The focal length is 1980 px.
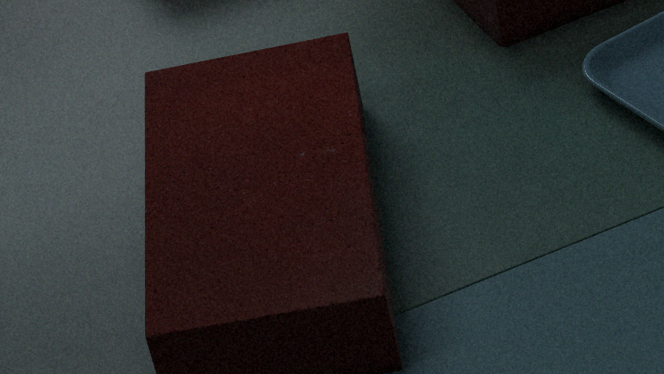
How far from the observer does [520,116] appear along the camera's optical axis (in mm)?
1136

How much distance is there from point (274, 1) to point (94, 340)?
0.324 metres

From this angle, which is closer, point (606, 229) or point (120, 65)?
point (606, 229)

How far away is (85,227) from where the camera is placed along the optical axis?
1.119 metres

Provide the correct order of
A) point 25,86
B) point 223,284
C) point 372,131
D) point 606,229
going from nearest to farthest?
1. point 223,284
2. point 606,229
3. point 372,131
4. point 25,86

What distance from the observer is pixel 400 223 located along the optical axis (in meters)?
1.075

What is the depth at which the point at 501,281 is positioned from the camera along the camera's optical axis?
3.351 ft

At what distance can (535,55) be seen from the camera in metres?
1.181

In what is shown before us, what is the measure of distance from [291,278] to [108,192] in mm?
207

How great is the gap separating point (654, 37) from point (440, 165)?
0.159 m

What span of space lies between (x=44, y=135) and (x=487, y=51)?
0.273 metres

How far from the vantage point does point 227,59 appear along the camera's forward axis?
44.92 inches

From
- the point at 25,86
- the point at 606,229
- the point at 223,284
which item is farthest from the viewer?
the point at 25,86

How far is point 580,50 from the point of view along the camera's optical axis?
46.38 inches

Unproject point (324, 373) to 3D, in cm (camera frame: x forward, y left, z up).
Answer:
(97.7, 0.4, -9.2)

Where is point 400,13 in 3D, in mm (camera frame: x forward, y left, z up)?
(1243, -43, 109)

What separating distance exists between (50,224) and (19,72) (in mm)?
168

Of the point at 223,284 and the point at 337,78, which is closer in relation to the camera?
the point at 223,284

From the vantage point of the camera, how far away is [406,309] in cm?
101.9

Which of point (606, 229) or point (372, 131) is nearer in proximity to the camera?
point (606, 229)

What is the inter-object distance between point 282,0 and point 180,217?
28.9 centimetres

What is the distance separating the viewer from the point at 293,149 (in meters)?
1.058

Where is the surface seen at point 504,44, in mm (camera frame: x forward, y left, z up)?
(1193, -104, 86)
